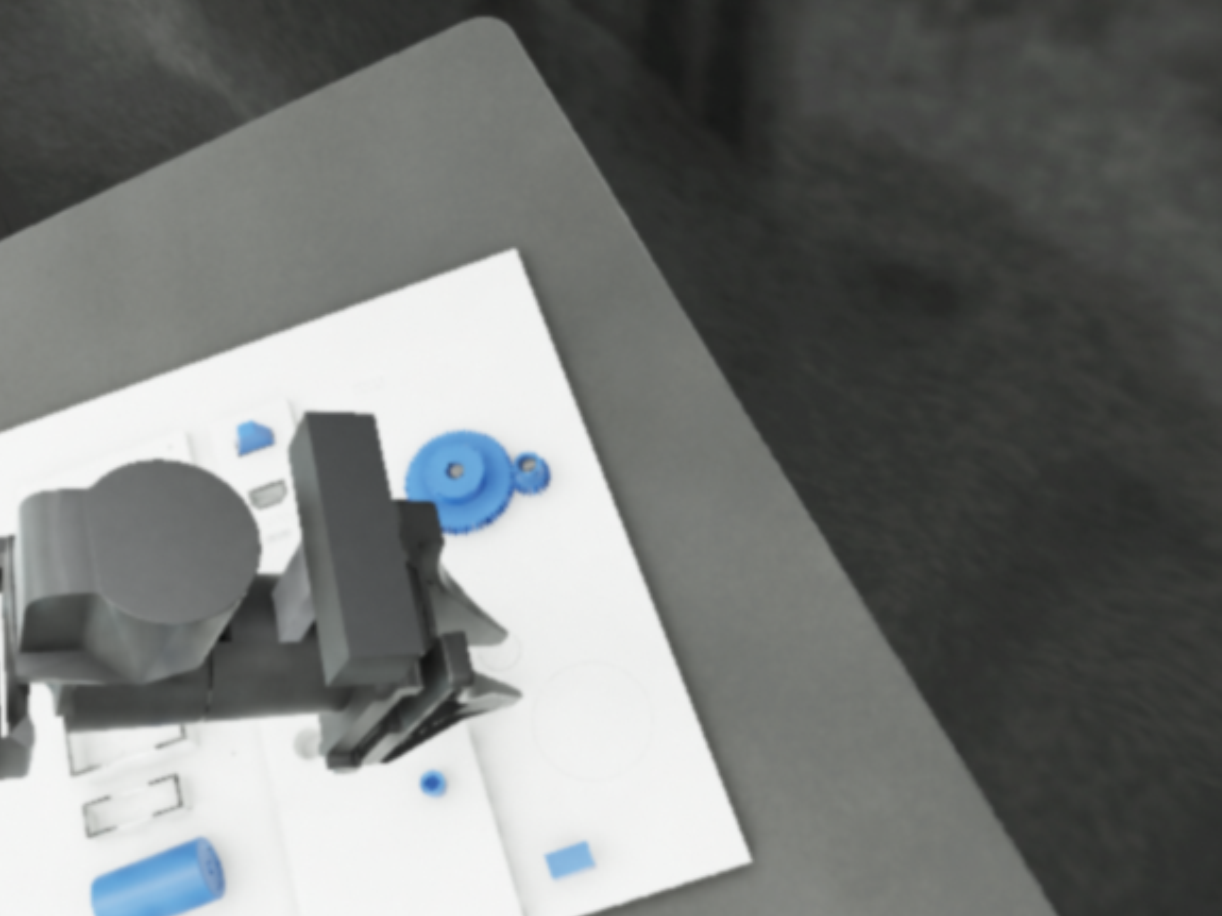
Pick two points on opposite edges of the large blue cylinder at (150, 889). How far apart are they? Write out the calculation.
Actual size: about 6.5 cm
Endpoints: (93, 912), (220, 863)
Apparent size = sqrt((220 - 93)^2 + (912 - 863)^2) = 136 px
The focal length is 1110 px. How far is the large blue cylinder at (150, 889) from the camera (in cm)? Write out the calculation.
Distance from the camera = focal length * actual size / apparent size = 1110 * 6.5 / 136 = 53.1 cm
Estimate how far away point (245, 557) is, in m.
0.346
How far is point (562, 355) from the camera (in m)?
0.656
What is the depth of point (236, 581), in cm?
34.1
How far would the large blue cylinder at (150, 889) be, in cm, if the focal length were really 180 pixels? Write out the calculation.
Distance from the camera = focal length * actual size / apparent size = 180 * 6.5 / 136 = 8.6 cm
